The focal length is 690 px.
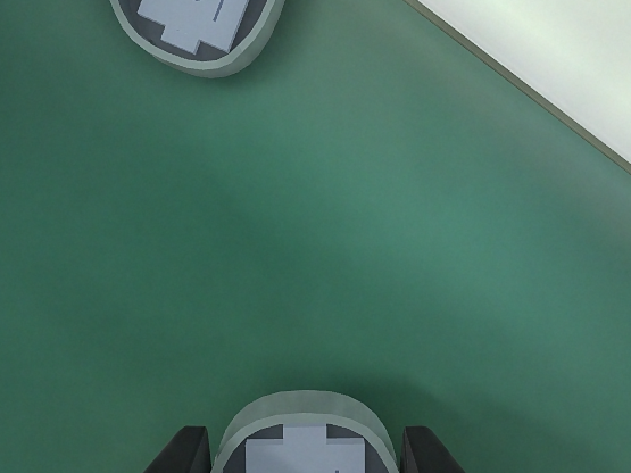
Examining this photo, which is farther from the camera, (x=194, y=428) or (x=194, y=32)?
(x=194, y=32)

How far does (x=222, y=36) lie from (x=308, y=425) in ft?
0.203

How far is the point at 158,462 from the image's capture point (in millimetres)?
73

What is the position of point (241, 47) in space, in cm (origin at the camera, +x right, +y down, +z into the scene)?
(-1.1, -2.9, 10.4)

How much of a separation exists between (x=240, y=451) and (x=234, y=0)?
69 mm

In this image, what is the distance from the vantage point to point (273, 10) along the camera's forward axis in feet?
0.350

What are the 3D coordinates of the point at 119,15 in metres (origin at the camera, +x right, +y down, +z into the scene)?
(-0.030, -0.034, 0.106)

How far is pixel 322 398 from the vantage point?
0.090 meters

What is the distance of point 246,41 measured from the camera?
0.104 m

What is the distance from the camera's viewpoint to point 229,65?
108 mm

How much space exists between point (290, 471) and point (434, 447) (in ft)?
0.069

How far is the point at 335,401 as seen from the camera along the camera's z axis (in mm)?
89

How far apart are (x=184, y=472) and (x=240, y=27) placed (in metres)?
0.071

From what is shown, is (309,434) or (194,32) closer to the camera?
(309,434)

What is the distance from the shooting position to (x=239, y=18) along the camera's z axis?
110 millimetres

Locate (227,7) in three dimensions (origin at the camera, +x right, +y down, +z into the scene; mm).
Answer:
(-14, -36, 109)

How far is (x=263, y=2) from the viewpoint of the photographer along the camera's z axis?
0.111 meters

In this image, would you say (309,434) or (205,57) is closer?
(309,434)

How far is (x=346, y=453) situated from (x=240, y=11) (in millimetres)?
69

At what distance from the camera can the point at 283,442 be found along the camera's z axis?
0.288 feet
